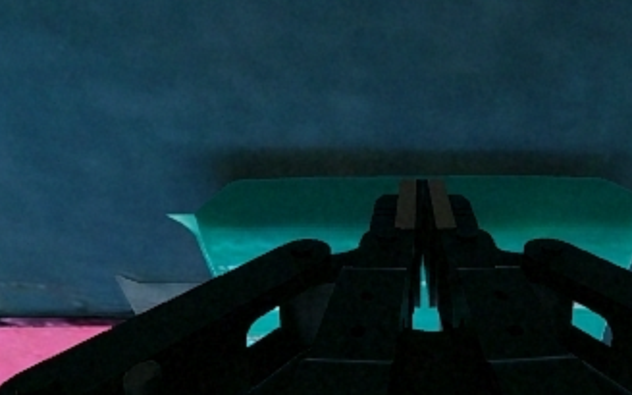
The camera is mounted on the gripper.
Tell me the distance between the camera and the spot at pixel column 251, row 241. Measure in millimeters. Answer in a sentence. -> It's 201 millimetres away.
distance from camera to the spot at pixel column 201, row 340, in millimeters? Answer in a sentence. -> It's about 93 millimetres away.
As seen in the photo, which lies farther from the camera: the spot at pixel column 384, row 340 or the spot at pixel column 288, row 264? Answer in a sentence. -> The spot at pixel column 288, row 264 is farther.
